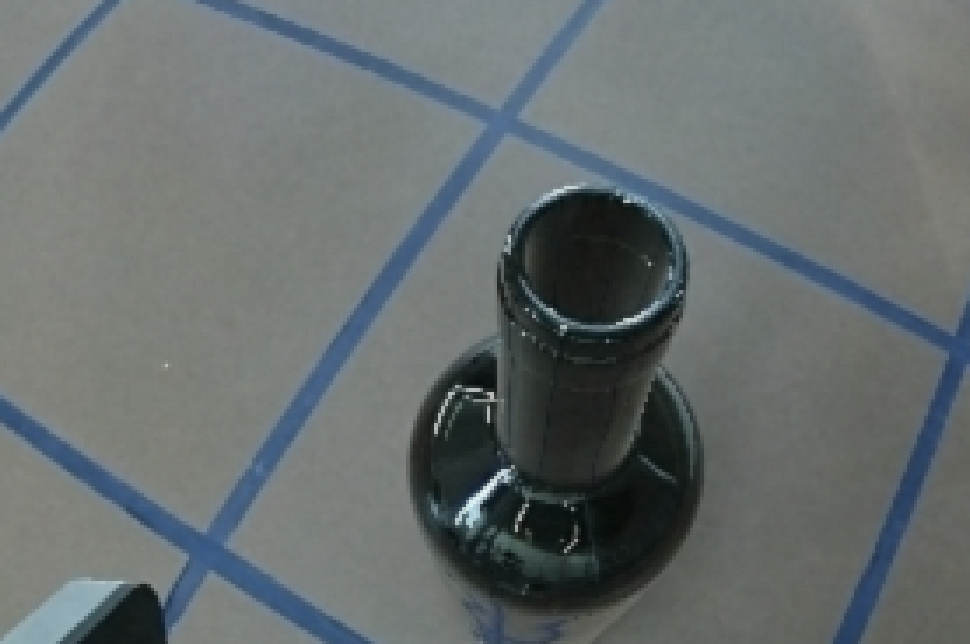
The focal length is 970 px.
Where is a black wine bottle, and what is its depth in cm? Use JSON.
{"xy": [600, 442], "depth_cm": 17.5}
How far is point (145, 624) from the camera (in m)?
0.077
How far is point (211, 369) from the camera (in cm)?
39.6
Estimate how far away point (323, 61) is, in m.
0.458
